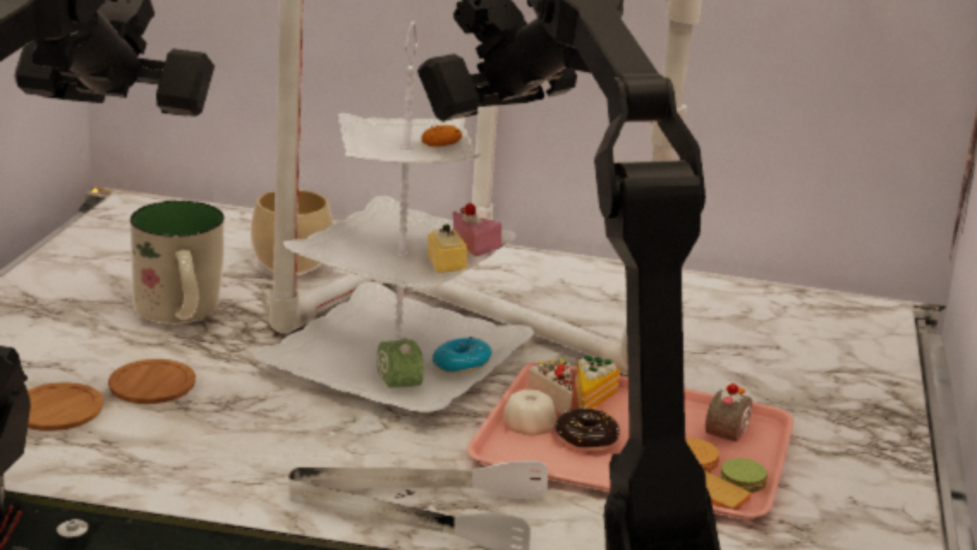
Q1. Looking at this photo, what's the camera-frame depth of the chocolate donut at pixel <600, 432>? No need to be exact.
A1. 5 ft.

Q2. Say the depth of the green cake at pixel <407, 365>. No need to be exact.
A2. 5 ft.

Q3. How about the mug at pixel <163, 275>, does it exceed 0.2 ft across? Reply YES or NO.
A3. YES.

